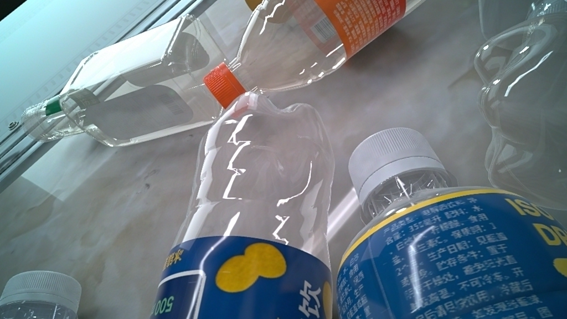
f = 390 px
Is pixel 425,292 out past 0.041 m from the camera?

Yes

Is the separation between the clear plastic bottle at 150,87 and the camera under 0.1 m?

No

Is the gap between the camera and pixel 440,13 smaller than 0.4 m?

Yes

